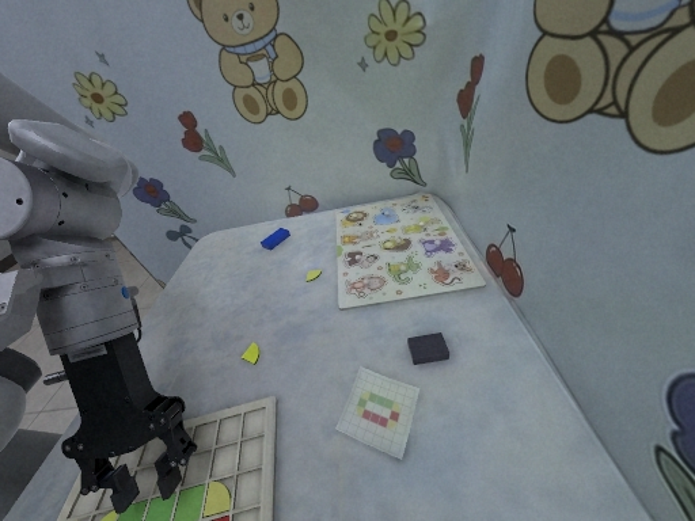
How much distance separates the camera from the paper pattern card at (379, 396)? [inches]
That's 11.7 inches.
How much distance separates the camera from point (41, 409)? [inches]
That's 49.3 inches.
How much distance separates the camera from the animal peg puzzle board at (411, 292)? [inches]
That's 15.7 inches.
